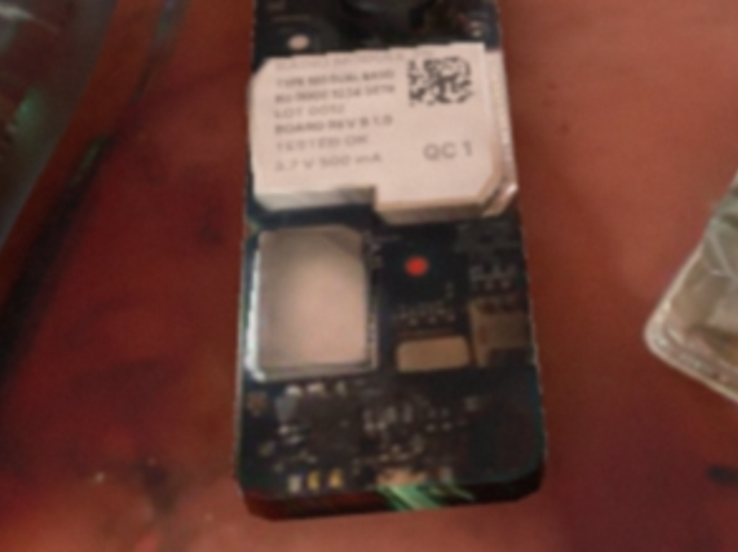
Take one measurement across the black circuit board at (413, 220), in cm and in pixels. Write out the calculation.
Real span ~ 4.5 cm
Endpoints: (244, 235), (519, 212)
Span in pixels = sqrt((519 - 244)**2 + (235 - 212)**2) = 276 px
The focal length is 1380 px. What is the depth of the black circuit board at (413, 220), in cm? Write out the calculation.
Distance from the camera = focal length * real span / span in pixels = 1380 * 4.5 / 276 = 22.5 cm
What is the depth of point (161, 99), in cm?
25.3
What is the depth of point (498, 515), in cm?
19.8
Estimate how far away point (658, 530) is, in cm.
19.5
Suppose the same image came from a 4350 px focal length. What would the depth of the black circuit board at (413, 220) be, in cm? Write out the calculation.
Distance from the camera = focal length * real span / span in pixels = 4350 * 4.5 / 276 = 70.9 cm
